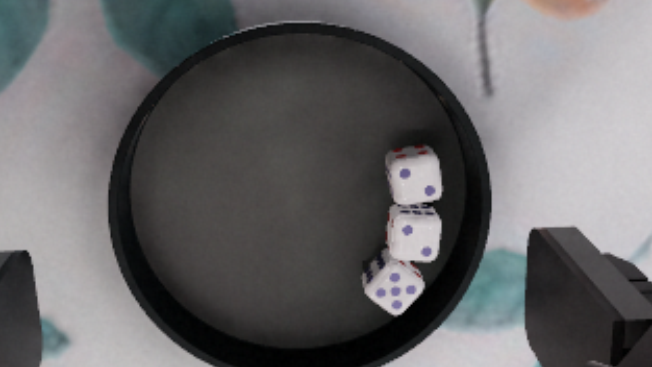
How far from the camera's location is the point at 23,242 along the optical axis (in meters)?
0.200

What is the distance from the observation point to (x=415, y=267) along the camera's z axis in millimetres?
201

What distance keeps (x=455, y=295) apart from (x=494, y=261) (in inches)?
0.82

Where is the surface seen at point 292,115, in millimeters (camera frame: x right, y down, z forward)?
(-8, -15, 191)

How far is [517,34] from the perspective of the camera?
0.632 ft

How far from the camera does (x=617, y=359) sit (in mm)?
113

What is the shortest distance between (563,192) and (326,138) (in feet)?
0.193

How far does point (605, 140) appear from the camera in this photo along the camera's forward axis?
0.202 meters

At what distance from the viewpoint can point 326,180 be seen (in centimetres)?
19.7

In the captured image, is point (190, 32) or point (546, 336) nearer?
point (546, 336)

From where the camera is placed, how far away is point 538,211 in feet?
0.677

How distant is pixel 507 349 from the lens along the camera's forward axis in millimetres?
217

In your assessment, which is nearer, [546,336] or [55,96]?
[546,336]

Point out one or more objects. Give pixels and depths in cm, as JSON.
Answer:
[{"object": "white die", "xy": [388, 278], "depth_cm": 19.3}]

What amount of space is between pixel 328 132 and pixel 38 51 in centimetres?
6.8

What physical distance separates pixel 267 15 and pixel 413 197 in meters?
0.051

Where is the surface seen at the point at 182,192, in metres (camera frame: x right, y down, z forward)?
(-0.033, 0.002, 0.195)
